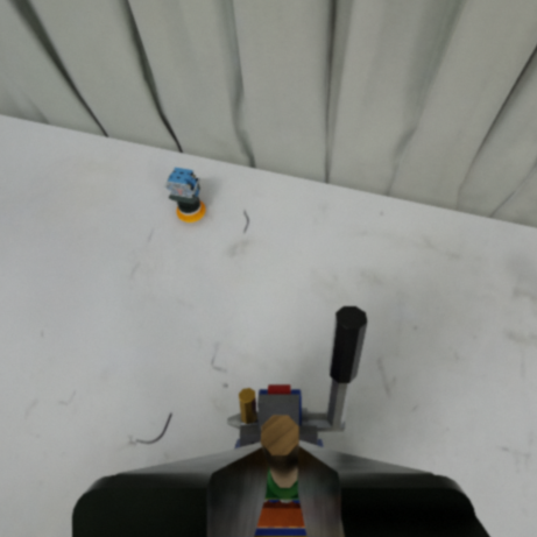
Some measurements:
L/R of the lever w.r.t. gripper: right
lateral move to align with the pin: 3.0 cm to the left
end effector aim correction toward the yellow button near <185, 188>: 13.3 cm to the left, then 15.8 cm up
jaw tips to the lever forward along the gripper's axis: 10.2 cm
